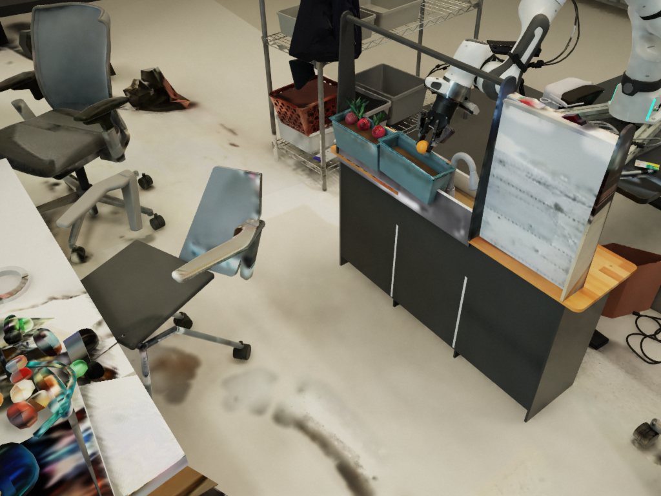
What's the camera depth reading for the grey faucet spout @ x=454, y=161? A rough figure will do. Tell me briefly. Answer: Approximately 6 ft.
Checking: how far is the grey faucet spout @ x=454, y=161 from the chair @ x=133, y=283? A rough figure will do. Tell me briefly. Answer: Roughly 4 ft in a straight line.
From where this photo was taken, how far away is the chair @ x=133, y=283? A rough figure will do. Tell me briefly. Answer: Roughly 6 ft.
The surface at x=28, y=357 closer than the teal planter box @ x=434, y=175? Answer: Yes.
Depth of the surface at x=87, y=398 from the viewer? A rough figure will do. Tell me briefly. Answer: I'd estimate 4 ft.
